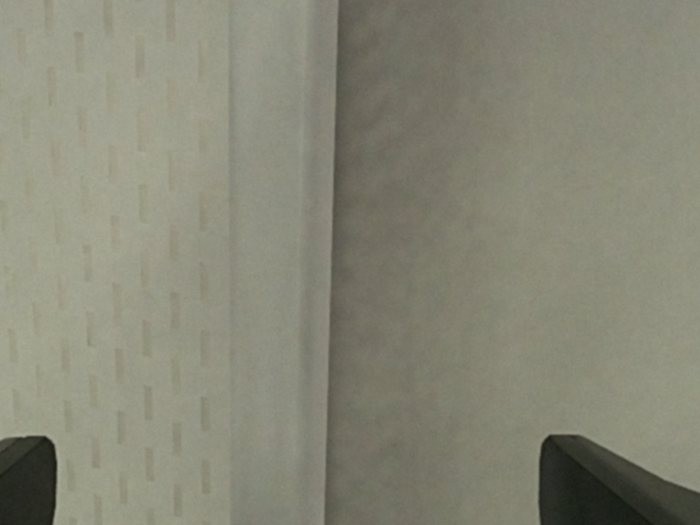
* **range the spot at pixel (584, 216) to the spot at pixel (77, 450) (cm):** 16
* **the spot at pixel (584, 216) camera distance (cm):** 27
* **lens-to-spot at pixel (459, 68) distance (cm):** 27
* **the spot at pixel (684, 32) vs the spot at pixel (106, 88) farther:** spot at pixel (106, 88)
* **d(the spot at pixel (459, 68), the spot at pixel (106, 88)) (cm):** 9
